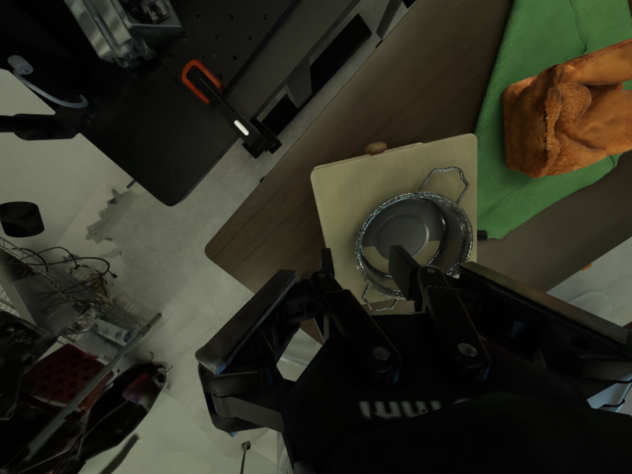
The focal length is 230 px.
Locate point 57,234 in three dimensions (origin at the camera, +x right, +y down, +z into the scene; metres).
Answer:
(-1.239, -0.010, 1.117)

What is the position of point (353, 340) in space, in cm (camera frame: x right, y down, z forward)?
(1.2, 3.3, 7.4)

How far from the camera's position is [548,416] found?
0.03 metres

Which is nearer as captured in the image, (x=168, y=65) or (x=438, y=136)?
(x=168, y=65)

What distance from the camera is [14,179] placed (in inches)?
40.71

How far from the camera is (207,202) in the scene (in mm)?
1055

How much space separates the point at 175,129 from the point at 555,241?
0.56m

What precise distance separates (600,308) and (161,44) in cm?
199.0

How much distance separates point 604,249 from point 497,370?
47.7 centimetres

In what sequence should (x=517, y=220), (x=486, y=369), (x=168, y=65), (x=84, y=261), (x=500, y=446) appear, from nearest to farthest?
1. (x=500, y=446)
2. (x=486, y=369)
3. (x=168, y=65)
4. (x=517, y=220)
5. (x=84, y=261)

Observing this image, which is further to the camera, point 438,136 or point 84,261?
point 84,261

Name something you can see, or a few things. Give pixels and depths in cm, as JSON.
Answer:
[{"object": "silver pot", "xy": [410, 220], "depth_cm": 22.3}]

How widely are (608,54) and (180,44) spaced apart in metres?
0.42

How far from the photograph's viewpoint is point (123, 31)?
0.22 meters

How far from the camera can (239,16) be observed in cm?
24.4

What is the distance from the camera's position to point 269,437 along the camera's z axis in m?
1.58

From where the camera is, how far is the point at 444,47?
0.27 m

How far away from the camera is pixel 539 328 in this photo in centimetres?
8.7
